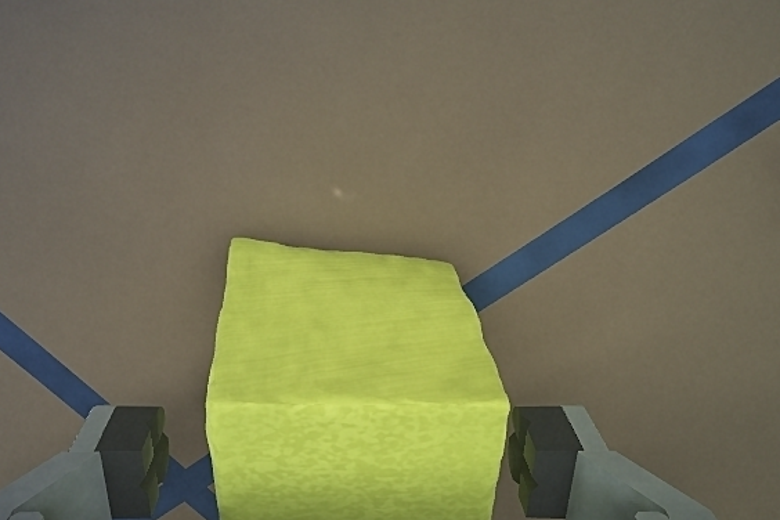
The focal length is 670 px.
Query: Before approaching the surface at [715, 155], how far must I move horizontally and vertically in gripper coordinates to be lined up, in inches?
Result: right: 3.6in and up: 2.1in
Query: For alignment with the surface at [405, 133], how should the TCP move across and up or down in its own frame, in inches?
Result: right: 0.6in and up: 2.3in
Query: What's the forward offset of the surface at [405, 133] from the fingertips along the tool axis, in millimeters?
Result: 33mm
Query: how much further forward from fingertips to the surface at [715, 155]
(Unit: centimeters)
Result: 3.3cm
